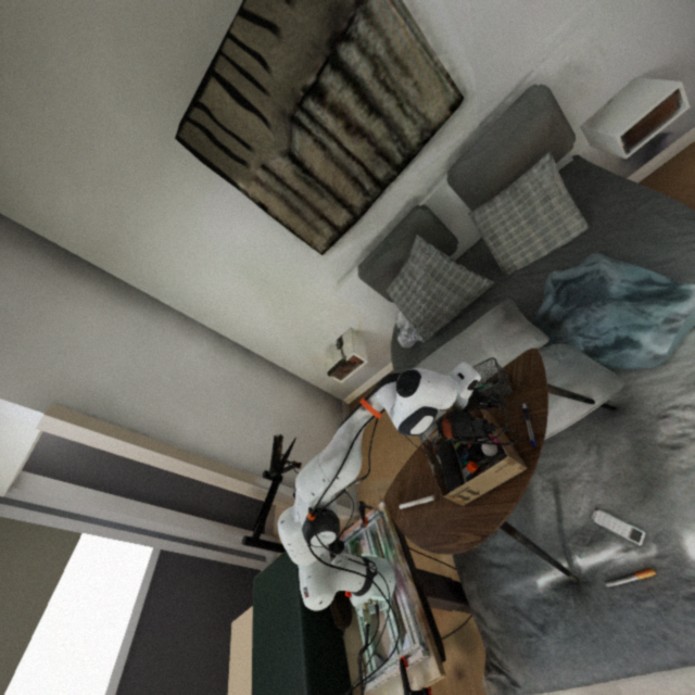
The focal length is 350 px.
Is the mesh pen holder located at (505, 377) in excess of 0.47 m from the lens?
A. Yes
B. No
A.
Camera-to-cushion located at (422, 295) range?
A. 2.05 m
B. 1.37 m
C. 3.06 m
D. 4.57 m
A.
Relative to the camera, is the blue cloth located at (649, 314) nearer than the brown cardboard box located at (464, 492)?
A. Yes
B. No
B.
